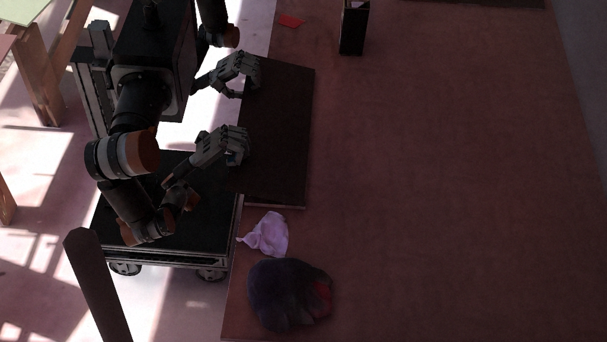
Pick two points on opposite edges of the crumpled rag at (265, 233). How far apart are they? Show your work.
Real size ≈ 13.2 cm
Opposite edges: (259, 248), (275, 211)
Size in pixels = √((275 − 259)² + (248 − 211)²) = 40 px
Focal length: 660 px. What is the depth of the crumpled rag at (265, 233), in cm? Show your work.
Depth = focal length × real size / size in pixels = 660 × 13.2 / 40 = 217.8 cm
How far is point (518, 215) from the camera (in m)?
2.21
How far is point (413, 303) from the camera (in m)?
1.98
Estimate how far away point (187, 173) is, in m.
2.23
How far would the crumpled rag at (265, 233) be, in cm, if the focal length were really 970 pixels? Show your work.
Depth = focal length × real size / size in pixels = 970 × 13.2 / 40 = 320.1 cm
